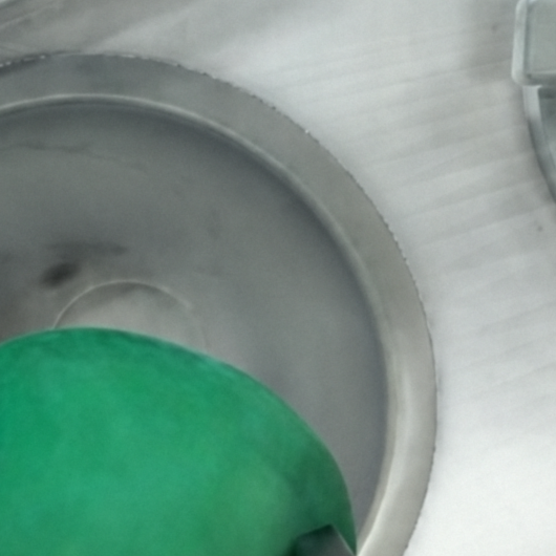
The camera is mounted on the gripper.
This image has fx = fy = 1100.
Let me check the distance from the spot at (379,421) to the spot at (418,319). In inches, please. Answer in JSON. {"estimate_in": 1.1}
distance from camera to the spot at (418,319) (inches)? Answer in JSON. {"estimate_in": 10.2}
What's the 3D distance the spot at (110,281) to the spot at (212,101) (inches)? Answer in JSON. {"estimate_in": 3.4}
